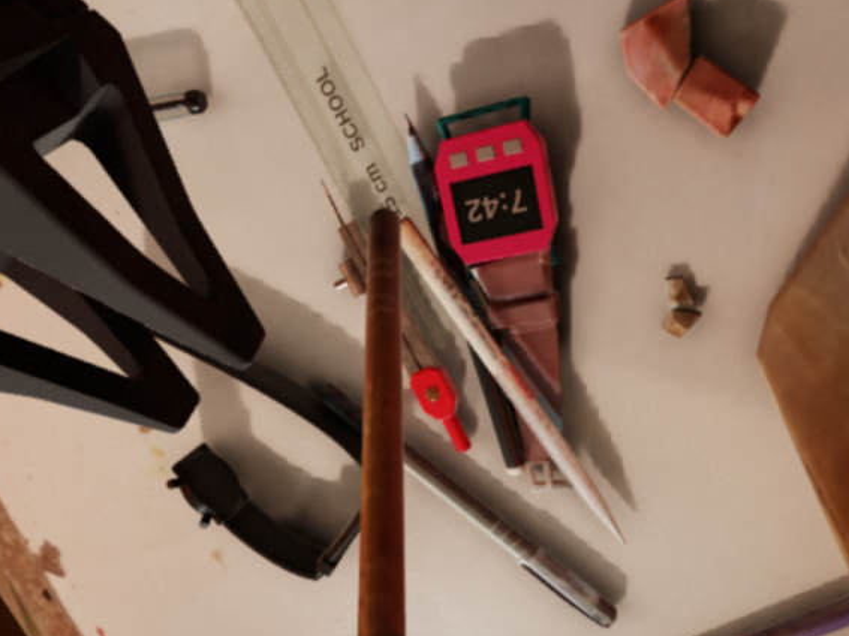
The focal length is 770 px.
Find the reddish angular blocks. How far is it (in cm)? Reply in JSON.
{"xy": [719, 98], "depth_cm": 23.0}
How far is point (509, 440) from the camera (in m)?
0.293
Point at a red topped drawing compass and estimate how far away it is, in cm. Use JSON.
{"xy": [433, 383], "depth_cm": 29.3}
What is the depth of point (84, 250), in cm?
14.2
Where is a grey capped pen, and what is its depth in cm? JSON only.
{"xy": [457, 497], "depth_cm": 30.7}
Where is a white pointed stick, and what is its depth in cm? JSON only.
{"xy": [484, 338], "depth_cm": 27.3}
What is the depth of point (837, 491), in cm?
16.3
